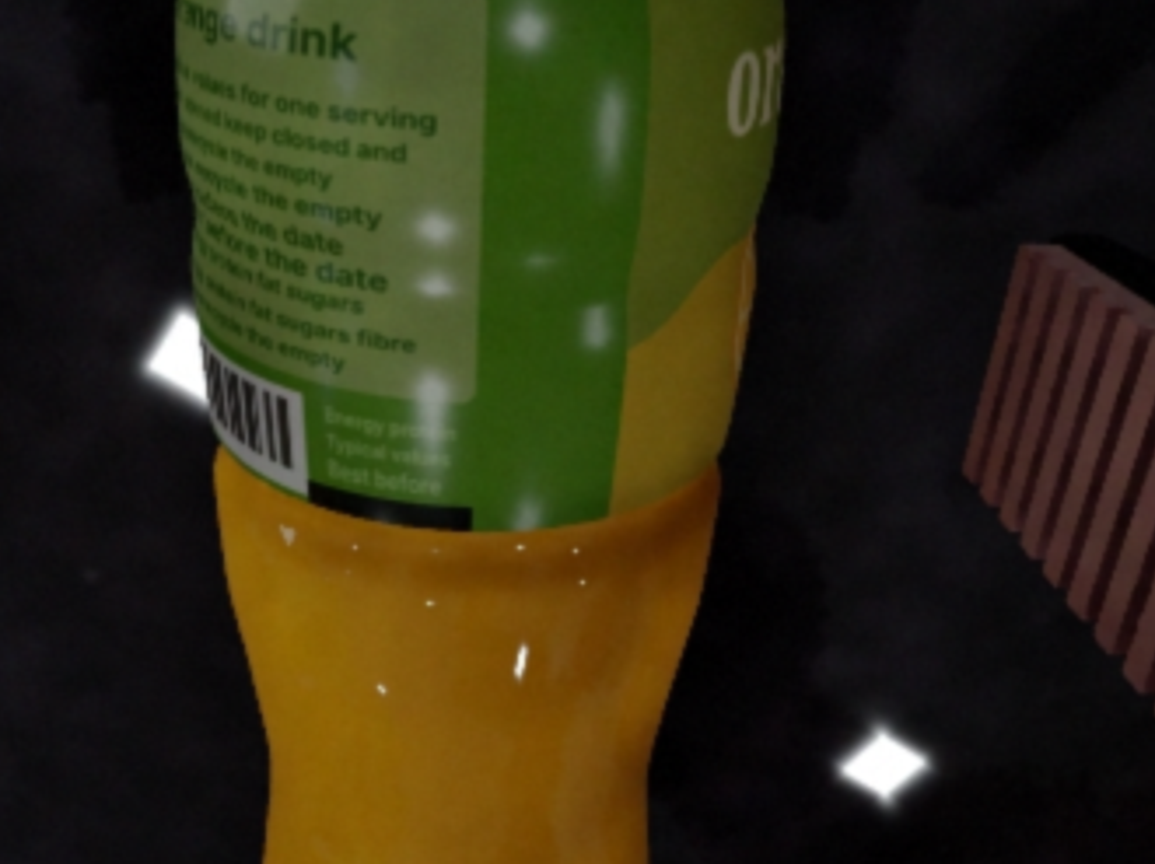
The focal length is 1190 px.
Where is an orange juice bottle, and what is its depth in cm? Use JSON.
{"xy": [442, 82], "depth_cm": 7.3}
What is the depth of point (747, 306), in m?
0.095
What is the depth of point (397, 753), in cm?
10.4
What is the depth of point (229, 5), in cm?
7.8
